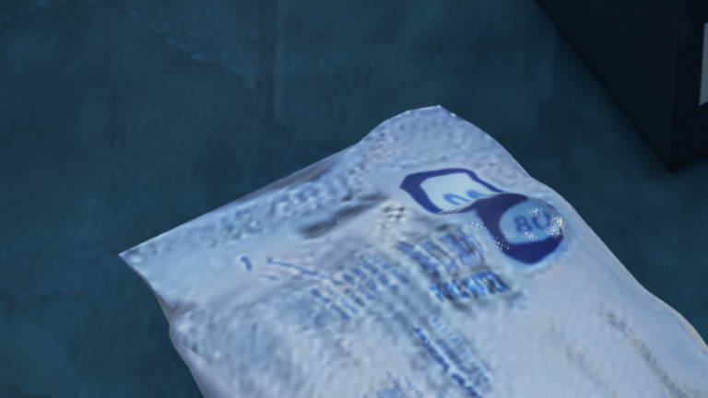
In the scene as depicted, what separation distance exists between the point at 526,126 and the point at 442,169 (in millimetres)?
124

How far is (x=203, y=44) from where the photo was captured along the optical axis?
2.515 ft

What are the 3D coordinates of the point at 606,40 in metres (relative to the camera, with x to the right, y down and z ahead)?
(0.078, -0.049, 0.721)

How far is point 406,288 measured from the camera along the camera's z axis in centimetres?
57.4

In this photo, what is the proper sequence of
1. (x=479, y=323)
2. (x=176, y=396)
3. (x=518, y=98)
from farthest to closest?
(x=518, y=98)
(x=176, y=396)
(x=479, y=323)

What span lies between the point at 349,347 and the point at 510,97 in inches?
7.76

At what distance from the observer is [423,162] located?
62.1 centimetres

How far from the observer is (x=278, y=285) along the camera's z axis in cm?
58.6

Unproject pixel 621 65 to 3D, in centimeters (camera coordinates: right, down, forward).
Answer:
(8.2, -4.1, 71.8)

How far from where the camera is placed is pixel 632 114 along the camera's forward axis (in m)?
0.728

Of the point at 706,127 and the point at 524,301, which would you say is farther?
the point at 706,127

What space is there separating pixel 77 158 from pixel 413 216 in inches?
7.08

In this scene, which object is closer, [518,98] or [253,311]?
[253,311]

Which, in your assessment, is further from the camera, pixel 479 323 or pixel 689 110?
pixel 689 110

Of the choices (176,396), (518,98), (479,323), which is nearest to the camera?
(479,323)

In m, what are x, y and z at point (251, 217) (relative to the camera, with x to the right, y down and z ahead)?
(-0.027, 0.005, 0.617)

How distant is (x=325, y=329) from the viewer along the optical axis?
571mm

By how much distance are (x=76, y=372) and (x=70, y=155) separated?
0.082 metres

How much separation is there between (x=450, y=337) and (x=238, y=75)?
216mm

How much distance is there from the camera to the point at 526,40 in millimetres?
757

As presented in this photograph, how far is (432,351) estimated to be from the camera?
563 mm

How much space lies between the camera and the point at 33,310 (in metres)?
0.710

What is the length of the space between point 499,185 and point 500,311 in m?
0.051
